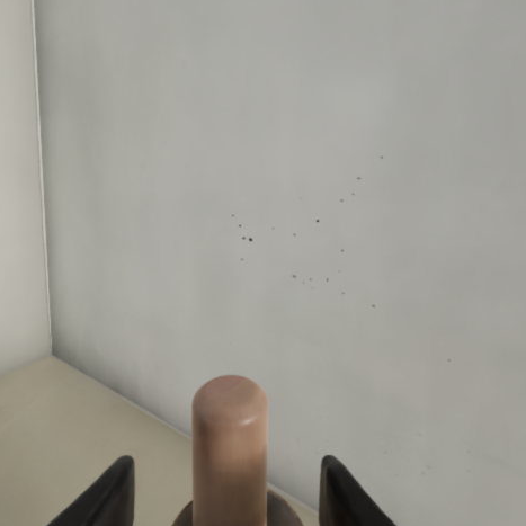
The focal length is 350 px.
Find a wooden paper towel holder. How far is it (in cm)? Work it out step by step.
Position in the image: (220, 462)
Edge pixels: (192, 456), (267, 456)
Span in pixels = 267 − 192 = 75 px
Actual span ≈ 2.4 cm
Depth = focal length × actual span / span in pixels = 350 × 2.4 / 75 = 11.2 cm
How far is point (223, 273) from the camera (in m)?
0.464
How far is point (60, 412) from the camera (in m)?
0.584
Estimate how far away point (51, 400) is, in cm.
61.7
